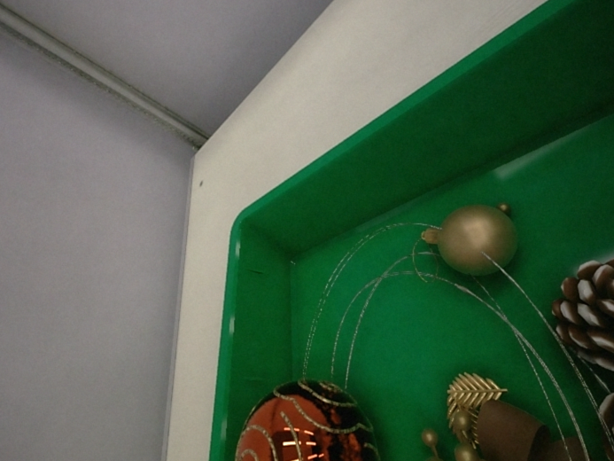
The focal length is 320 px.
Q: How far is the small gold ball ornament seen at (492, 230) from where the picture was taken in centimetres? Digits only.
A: 13.2
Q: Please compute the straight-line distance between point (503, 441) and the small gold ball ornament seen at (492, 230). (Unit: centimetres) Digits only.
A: 7.8
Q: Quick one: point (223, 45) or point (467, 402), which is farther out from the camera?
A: point (223, 45)
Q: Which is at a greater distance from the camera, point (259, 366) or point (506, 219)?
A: point (259, 366)
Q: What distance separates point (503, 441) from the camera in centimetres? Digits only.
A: 11.1
